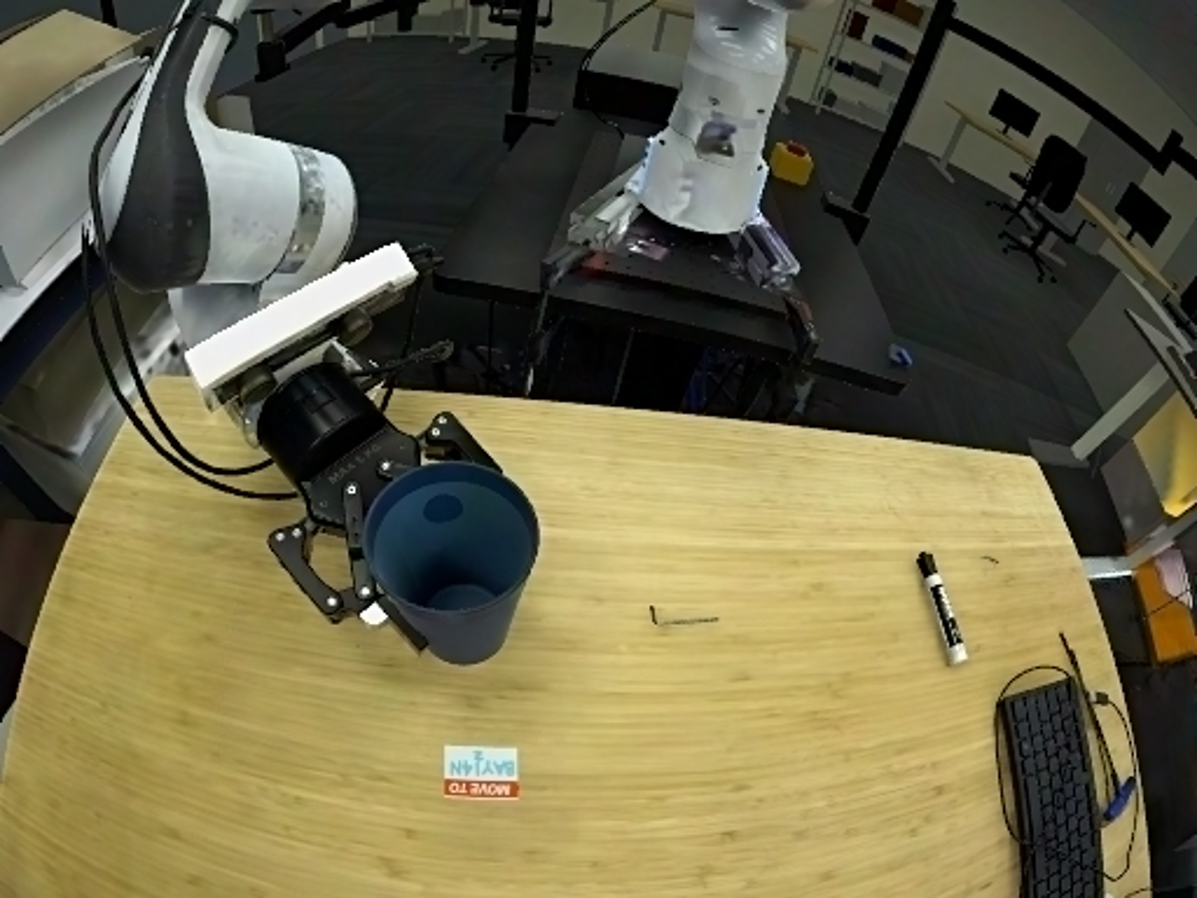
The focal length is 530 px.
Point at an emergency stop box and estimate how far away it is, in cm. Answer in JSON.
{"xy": [793, 167], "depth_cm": 86.7}
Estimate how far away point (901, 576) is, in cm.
46.5
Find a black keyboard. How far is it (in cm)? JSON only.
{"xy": [1048, 740], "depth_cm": 34.0}
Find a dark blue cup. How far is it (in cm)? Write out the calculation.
Location: (426, 517)
Edge pixels: (400, 474), (512, 617)
Apparent size = √((512 − 400)² + (617 − 474)²) = 182 px
True size ≈ 9.2 cm
Distance from the camera = focal length × true size ÷ apparent size = 530 × 9.2 ÷ 182 = 26.8 cm
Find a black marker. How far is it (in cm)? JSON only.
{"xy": [933, 585], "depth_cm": 44.6}
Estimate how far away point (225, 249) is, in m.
0.229
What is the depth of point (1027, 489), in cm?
57.9
